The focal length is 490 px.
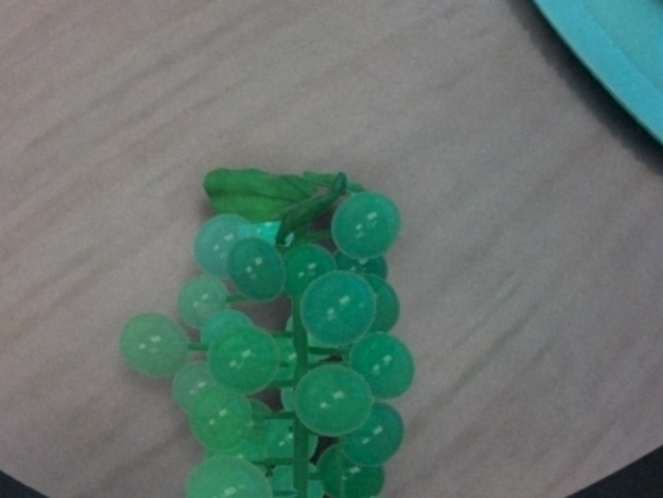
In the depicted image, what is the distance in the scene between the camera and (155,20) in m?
0.179

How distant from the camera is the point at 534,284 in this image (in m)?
0.160

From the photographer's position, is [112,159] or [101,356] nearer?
[101,356]

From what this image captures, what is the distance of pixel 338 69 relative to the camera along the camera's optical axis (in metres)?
0.179

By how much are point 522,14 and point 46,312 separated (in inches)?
9.24

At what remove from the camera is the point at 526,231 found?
0.166 meters

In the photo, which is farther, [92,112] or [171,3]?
[171,3]

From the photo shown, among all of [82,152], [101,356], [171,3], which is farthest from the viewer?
[171,3]

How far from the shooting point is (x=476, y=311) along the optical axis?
0.154m

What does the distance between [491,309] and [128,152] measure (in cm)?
13.3

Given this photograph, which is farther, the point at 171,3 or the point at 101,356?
the point at 171,3

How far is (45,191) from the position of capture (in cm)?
15.0

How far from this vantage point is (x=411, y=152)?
17.0cm

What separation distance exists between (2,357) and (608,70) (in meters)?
0.257

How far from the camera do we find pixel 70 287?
0.140 m

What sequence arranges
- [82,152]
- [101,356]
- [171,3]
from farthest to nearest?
[171,3], [82,152], [101,356]

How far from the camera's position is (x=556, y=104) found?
18.9cm

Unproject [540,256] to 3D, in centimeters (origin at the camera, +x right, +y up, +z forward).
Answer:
(7.4, -0.2, 16.4)

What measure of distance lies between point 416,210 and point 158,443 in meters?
0.110

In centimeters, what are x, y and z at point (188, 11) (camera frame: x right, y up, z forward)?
(-5.7, 10.0, 18.2)

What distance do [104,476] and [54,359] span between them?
1.56 inches

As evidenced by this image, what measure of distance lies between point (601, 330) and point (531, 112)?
89mm

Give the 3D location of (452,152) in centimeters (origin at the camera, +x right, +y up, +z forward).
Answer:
(4.4, 3.5, 17.3)
